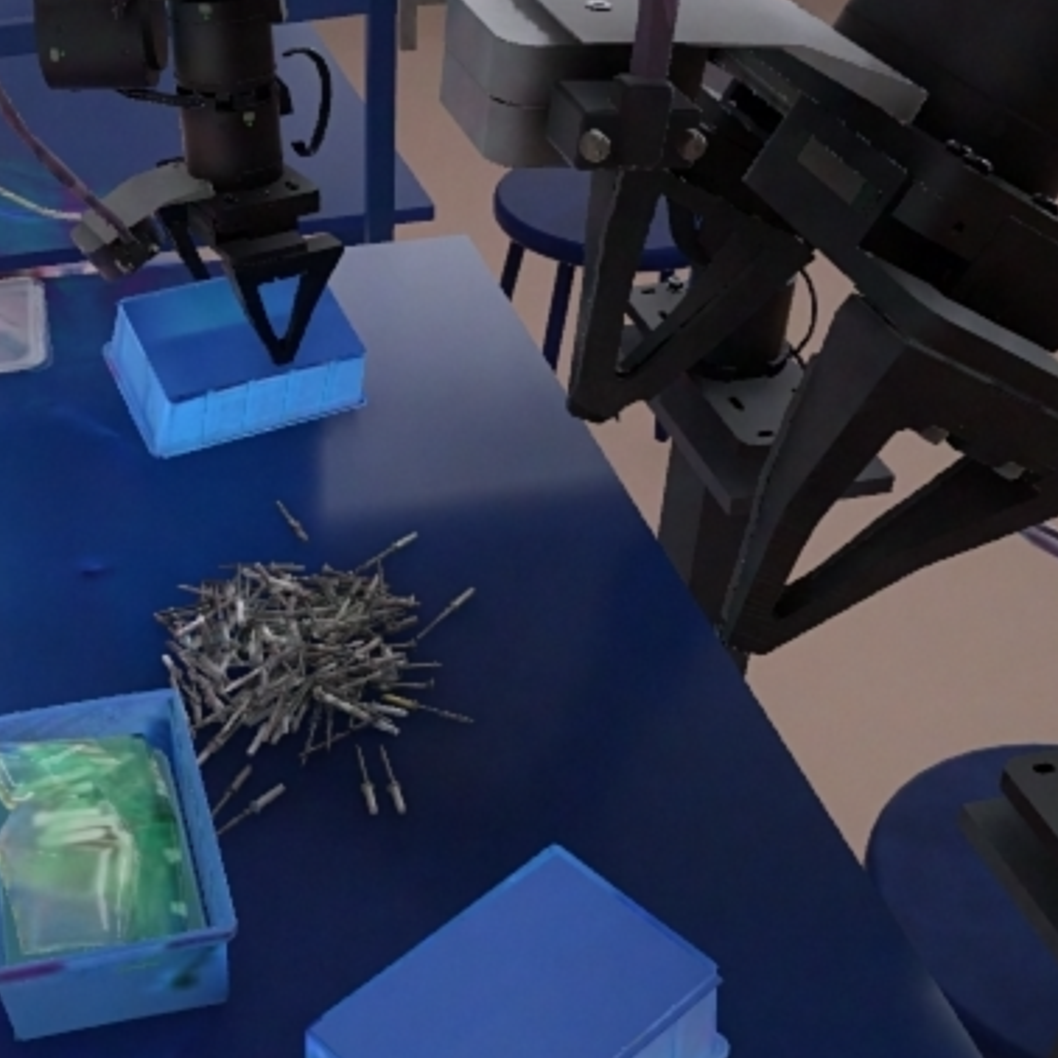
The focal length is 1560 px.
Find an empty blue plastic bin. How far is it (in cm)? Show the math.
Pixel: (158, 365)
Endpoints: (215, 277), (256, 433)
Span in pixels = sqrt((256 - 215)**2 + (433 - 277)**2) = 161 px
Real span ~ 10.1 cm
Depth = focal length * real span / span in pixels = 1560 * 10.1 / 161 = 97.9 cm
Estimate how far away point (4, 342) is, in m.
1.054
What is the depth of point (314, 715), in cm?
76.2
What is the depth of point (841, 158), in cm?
28.8
